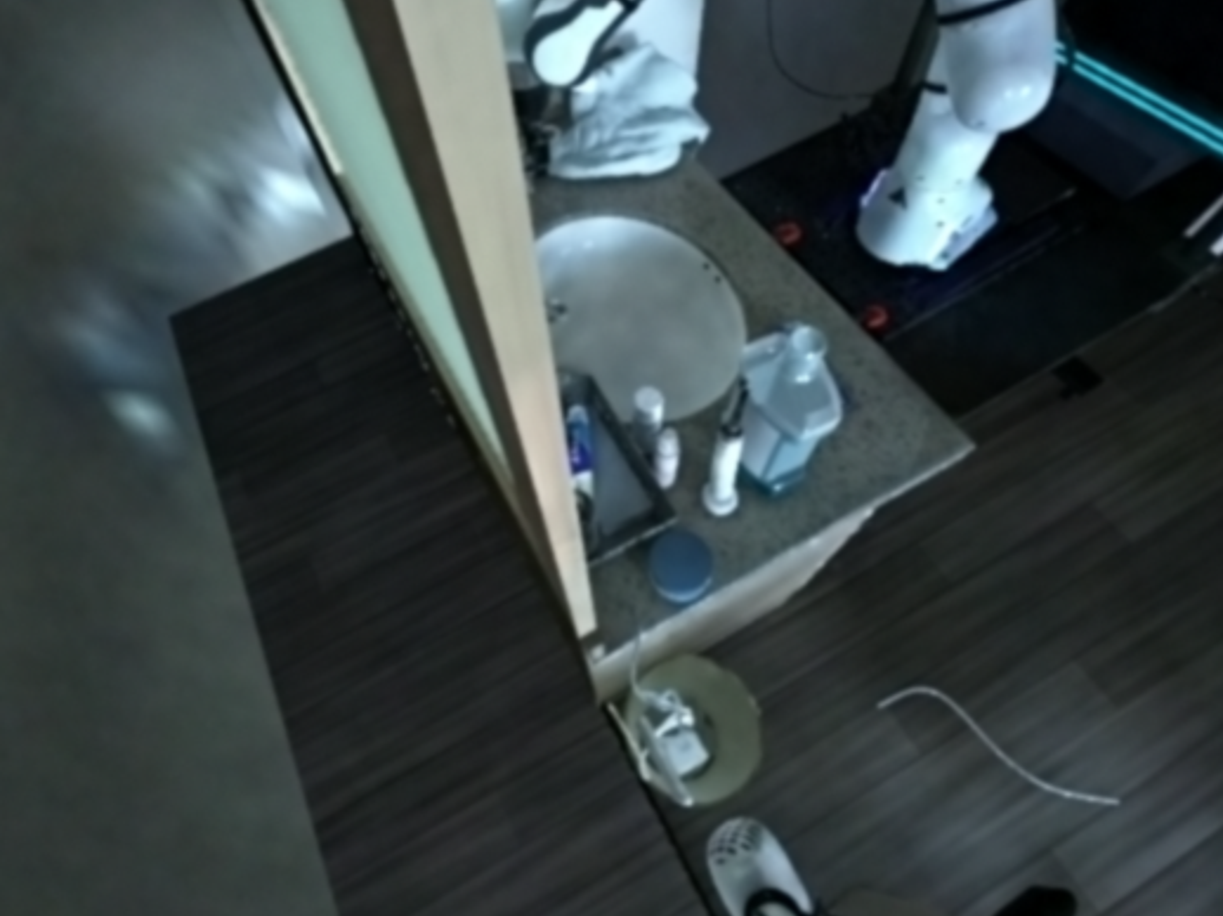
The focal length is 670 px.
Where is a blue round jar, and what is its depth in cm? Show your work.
Pixel: (674, 558)
Edge pixels: (681, 531), (681, 601)
Size in the image = 601 − 531 = 70 px
True size ≈ 8.1 cm
Depth = focal length × true size ÷ size in the image = 670 × 8.1 ÷ 70 = 77.5 cm
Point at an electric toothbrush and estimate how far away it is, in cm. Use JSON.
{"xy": [718, 489], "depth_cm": 83.4}
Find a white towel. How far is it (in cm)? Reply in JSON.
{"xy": [638, 90], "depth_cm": 117.7}
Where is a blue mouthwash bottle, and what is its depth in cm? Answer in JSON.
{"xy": [808, 414], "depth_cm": 69.6}
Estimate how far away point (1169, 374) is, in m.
1.857
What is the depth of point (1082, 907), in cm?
133.9
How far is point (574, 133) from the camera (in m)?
1.182
